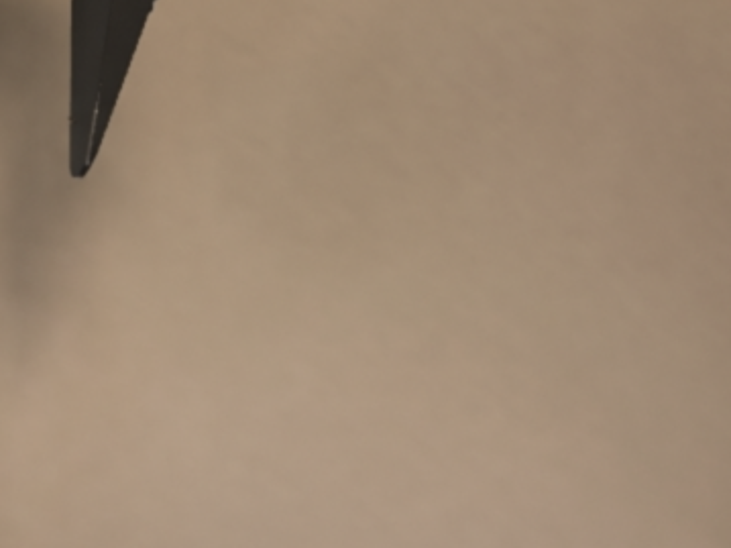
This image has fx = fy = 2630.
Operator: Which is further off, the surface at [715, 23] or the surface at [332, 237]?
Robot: the surface at [715, 23]
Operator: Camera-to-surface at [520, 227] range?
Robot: 52.1 cm
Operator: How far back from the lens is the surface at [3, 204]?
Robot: 46.0 cm
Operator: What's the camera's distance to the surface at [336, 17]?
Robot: 54.3 cm
